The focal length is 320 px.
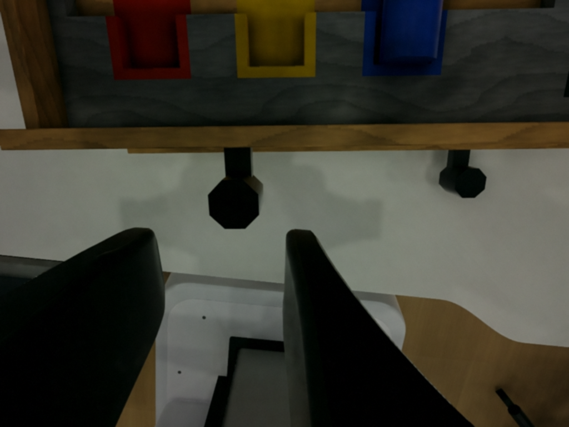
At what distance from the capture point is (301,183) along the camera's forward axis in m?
0.18

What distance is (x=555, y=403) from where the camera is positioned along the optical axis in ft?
3.72

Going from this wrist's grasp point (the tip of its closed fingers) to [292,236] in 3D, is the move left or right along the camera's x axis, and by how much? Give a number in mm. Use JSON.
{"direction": "right", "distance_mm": 16}

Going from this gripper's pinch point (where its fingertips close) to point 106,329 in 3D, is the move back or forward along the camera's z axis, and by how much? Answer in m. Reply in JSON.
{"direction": "back", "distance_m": 0.022}

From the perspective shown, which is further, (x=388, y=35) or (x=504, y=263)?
(x=504, y=263)

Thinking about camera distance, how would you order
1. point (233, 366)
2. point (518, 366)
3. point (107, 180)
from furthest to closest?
point (518, 366), point (233, 366), point (107, 180)

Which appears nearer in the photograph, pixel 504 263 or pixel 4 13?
pixel 4 13

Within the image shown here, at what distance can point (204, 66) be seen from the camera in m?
0.09

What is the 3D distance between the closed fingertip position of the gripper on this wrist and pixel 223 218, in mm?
17

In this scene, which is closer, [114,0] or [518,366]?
[114,0]

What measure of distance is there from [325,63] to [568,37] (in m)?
0.07

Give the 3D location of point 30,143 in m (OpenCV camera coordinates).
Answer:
(-0.062, -0.017, 0.077)

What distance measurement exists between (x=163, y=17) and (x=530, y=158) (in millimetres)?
195

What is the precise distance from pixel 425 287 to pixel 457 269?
0.86 inches

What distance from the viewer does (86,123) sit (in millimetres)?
96

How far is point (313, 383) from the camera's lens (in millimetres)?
30

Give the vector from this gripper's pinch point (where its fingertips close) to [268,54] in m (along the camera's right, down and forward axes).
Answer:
(0.010, -0.059, 0.021)

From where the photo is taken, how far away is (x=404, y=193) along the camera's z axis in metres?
0.18

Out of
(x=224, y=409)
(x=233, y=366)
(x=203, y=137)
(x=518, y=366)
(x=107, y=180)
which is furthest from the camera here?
(x=518, y=366)

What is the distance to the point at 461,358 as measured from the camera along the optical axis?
108.9cm

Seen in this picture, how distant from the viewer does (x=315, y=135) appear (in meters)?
0.08

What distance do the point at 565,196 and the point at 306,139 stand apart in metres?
0.19

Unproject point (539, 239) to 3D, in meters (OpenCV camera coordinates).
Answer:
(0.153, 0.016, 0.191)

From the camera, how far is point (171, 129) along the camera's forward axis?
0.08 m

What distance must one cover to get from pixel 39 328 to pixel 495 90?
0.12 meters

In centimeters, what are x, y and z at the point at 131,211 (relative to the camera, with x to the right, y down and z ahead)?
(-9.1, -0.1, 18.9)

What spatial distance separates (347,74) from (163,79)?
0.05m
